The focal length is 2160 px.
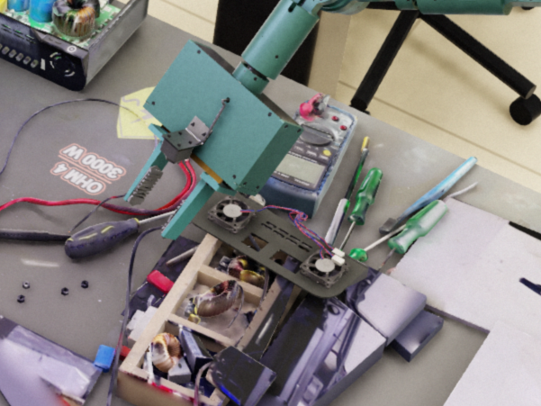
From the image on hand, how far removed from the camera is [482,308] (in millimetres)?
2434

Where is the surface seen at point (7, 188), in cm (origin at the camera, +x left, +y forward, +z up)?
(30.2, 248.3, 1.7)

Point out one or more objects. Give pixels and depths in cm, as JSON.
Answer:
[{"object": "green screwdriver", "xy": [417, 222], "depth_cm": 249.4}, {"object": "black panel", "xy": [219, 224], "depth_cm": 241.5}, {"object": "office chair", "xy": [490, 60], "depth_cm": 382.8}, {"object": "wooden parts box", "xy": [139, 392], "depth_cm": 227.0}]

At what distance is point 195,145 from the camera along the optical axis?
220.7 cm

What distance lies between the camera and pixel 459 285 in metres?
2.454

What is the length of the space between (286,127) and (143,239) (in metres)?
0.338

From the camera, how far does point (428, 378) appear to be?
2.364 m

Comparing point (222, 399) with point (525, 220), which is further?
point (525, 220)

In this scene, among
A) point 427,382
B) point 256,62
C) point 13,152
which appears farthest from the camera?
point 13,152

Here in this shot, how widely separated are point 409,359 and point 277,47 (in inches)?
15.78

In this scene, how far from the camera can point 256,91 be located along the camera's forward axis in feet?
7.263

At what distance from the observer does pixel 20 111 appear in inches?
101.34

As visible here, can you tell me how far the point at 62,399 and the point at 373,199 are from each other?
18.60 inches

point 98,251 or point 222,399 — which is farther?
point 98,251

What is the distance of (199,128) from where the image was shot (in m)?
2.218

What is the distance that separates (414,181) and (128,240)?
36.2cm

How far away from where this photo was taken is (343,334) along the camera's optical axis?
234.8cm

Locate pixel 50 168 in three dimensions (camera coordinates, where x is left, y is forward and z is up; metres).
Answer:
(0.255, 2.514, 0.040)
